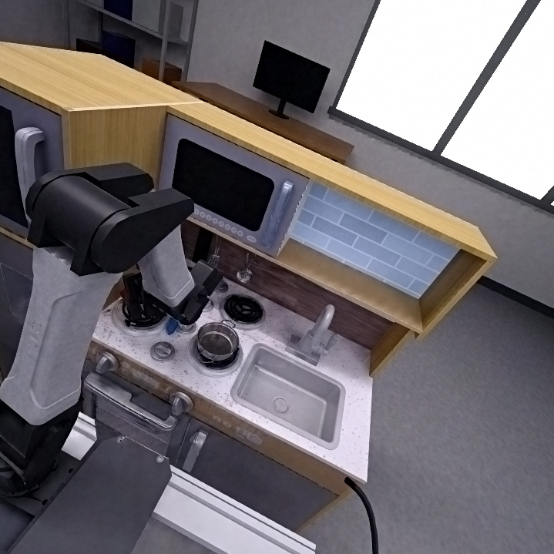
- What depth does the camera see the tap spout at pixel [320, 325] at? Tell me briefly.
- Around 691 mm.
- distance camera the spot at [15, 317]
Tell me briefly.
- 736 mm.
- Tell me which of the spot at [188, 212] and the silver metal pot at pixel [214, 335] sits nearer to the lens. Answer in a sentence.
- The spot at [188, 212] is the nearer one.
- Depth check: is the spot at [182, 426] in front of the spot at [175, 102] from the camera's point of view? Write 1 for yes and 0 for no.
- 0
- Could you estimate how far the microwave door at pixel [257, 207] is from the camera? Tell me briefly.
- Roughly 663 mm.
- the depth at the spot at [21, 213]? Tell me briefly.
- 551 mm from the camera.
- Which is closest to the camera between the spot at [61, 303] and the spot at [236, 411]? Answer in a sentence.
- The spot at [61, 303] is closest.
